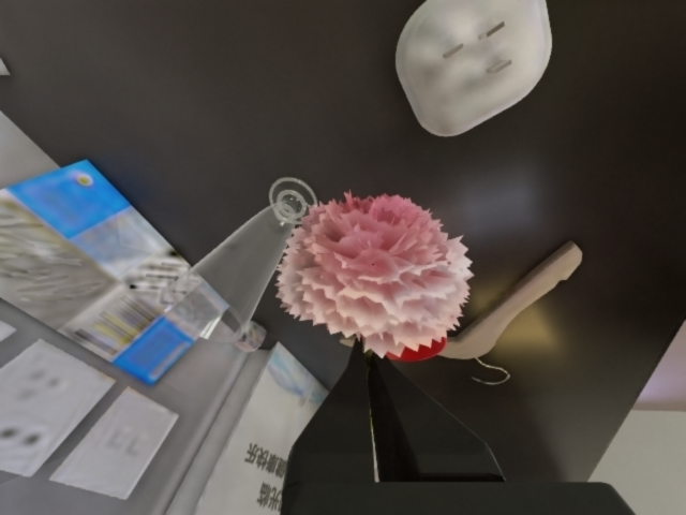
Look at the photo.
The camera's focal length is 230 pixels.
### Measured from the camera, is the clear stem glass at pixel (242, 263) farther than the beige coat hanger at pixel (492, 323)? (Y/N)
N

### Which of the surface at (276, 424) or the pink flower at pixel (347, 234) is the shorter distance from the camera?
The pink flower at pixel (347, 234), by the look of it.

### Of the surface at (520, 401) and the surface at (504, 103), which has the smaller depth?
That would be the surface at (504, 103).

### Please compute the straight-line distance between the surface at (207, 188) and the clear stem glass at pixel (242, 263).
Just about 16.4 centimeters.

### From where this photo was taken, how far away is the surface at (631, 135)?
Looks like 16.5 centimeters.

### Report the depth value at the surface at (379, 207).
Somewhere near 6.9 centimeters.

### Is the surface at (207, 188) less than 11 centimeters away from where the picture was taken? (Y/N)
N

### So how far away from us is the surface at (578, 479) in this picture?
Depth: 58.7 centimeters.

